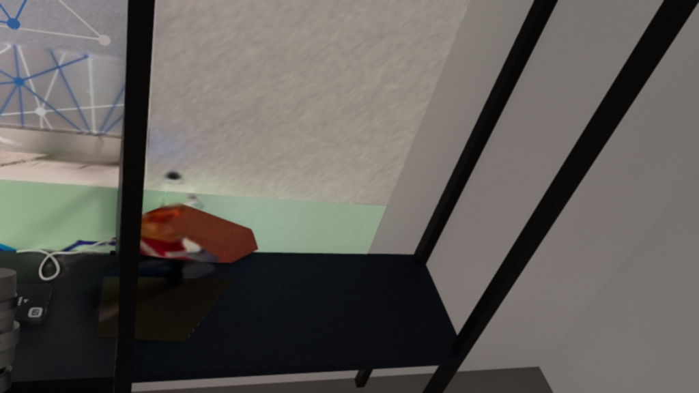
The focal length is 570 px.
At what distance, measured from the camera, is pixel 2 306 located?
751 millimetres

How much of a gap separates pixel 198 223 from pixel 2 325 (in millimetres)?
828

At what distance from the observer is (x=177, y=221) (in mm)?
1543

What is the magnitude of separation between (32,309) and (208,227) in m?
0.468

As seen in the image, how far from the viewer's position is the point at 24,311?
53.28 inches

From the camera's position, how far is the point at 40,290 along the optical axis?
1.407m

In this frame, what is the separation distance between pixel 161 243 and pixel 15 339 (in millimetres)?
775

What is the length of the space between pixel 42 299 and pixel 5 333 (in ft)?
2.313

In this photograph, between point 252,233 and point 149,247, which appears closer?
point 149,247

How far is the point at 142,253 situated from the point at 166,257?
0.227 ft

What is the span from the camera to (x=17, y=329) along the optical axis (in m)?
0.780

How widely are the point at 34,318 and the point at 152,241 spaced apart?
32.8cm

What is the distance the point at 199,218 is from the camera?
5.191 feet

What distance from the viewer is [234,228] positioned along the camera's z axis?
1644mm

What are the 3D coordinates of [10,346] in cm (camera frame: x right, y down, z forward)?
(-45.3, 20.0, 76.5)

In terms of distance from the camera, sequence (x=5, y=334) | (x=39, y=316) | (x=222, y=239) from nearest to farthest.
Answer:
(x=5, y=334) → (x=39, y=316) → (x=222, y=239)

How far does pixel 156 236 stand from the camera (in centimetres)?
152.6

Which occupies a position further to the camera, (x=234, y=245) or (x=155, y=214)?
(x=234, y=245)

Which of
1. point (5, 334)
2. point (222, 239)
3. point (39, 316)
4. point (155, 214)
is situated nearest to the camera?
point (5, 334)

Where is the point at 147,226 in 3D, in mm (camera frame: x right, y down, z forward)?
(-530, 78, 1498)

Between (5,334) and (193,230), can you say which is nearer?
(5,334)

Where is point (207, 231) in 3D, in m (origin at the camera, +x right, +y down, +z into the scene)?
(-0.394, 0.098, 1.592)

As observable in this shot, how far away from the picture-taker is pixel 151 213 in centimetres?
150.3
